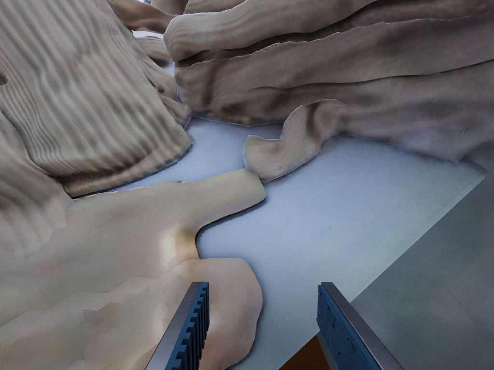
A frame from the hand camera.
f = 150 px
shift to point the jaws at the stacked knitwear located at (x=204, y=54):
Left by 2.6 inches, up by 9.2 inches
which closer to hand, point (x=310, y=146) or point (x=439, y=89):
Point (x=310, y=146)
point (x=369, y=106) alignment move from the gripper axis:
Right by 5.5 inches, up by 5.9 inches
TCP approach offset of the stacked knitwear located at (x=204, y=54):
5.8 inches
point (x=369, y=106) camera range:
7.2 inches
